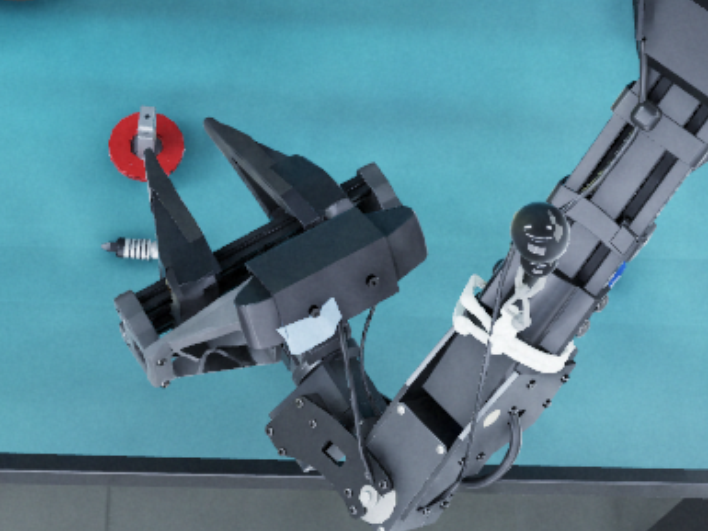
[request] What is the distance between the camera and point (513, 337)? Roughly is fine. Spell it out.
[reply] Thirty inches
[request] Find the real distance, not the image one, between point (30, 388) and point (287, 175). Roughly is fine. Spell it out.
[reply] Eight inches
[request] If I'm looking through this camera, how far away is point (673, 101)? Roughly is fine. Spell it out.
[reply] Twenty-eight inches
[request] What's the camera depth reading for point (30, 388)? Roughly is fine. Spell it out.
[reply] Thirty-seven inches
